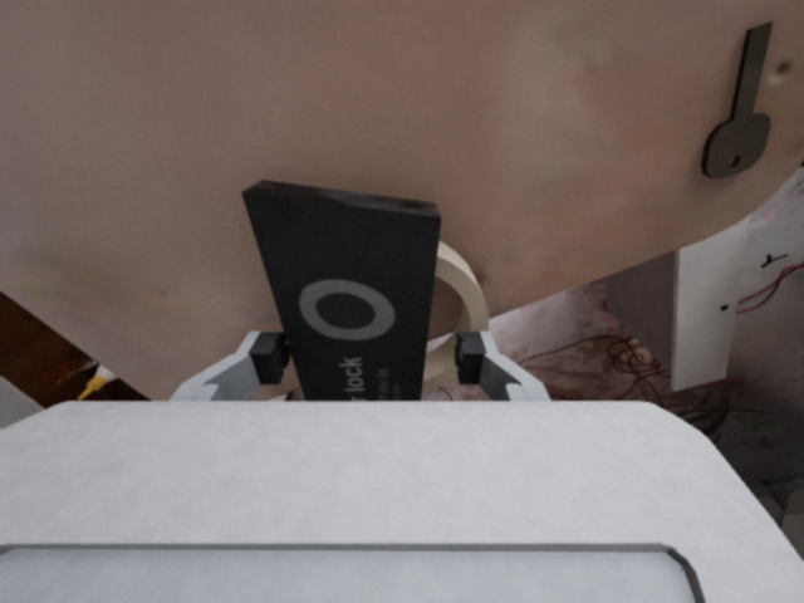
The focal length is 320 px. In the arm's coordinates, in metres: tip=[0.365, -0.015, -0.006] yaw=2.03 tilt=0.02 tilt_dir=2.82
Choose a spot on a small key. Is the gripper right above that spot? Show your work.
Small key: pixel (741, 142)
Where the gripper would land: (373, 325)
Gap right in the picture ≈ 0.158 m
Gap up in the picture ≈ 0.081 m
Picture right, in the arm's axes = (cos(yaw), sin(yaw)) = (cos(2.03), sin(2.03)) = (-0.443, 0.896)
Picture up, in the arm's axes = (-sin(yaw), cos(yaw)) = (-0.896, -0.443)
Move = gap right × picture right + gap up × picture up = 0.158 × (-0.443, 0.896) + 0.081 × (-0.896, -0.443) = (-0.143, 0.106) m
Goal = tip + move = (0.365, -0.015) + (-0.143, 0.106) = (0.222, 0.091) m
Distance to move = √((-0.143)² + 0.106²) = 0.178 m
Lined up (within 0.02 m)? 0.178 ≥ 0.02, so no
